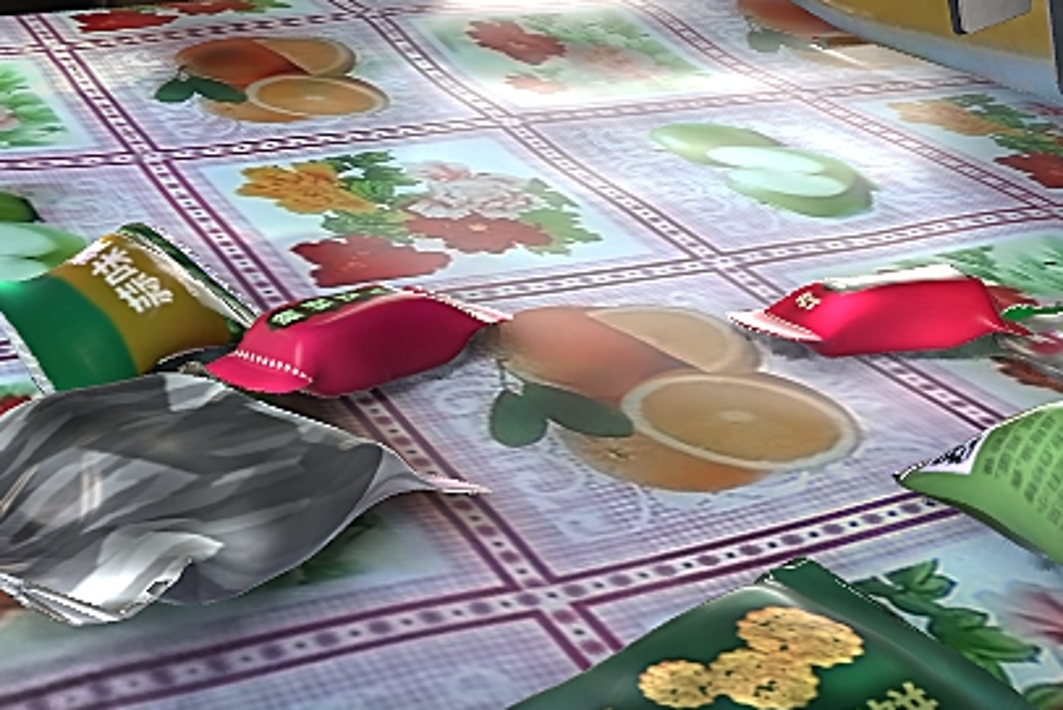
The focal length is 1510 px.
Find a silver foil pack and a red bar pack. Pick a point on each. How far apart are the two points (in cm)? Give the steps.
Silver foil pack: pixel (134, 454), depth ≈ 25.5 cm
Red bar pack: pixel (936, 318), depth ≈ 35.6 cm
Gap in the image plane ≈ 17.5 cm
Depth gap = 35.6 − 25.5 = 10.1 cm
Distance = √(gap in the image plane² + depth gap²) = √(17.5² + 10.1²) = 20.2 cm
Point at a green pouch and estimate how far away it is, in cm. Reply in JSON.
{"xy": [1043, 485], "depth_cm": 27.5}
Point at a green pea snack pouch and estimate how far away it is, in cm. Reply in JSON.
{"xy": [147, 279], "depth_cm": 33.5}
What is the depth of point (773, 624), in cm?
24.9
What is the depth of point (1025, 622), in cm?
26.8
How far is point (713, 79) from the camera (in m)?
0.577
